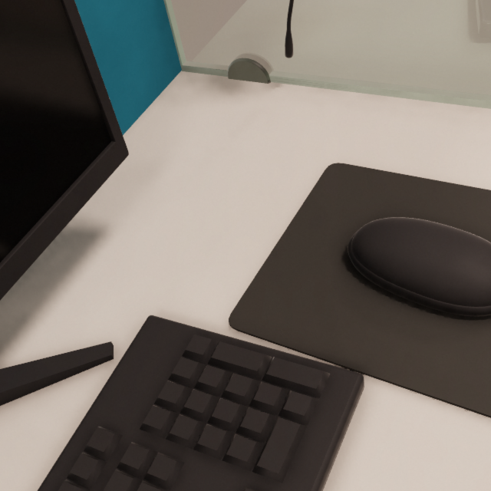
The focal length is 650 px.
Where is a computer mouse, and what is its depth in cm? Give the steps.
Location: (440, 283)
Edges: (421, 305), (448, 225)
Size in the image = √((448 − 421)² + (305 − 225)²) = 84 px
Physical size ≈ 5.4 cm
Distance = focal length × physical size / size in the image = 650 × 5.4 / 84 = 41.8 cm
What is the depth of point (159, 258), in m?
0.51
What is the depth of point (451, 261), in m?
0.40
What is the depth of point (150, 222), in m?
0.54
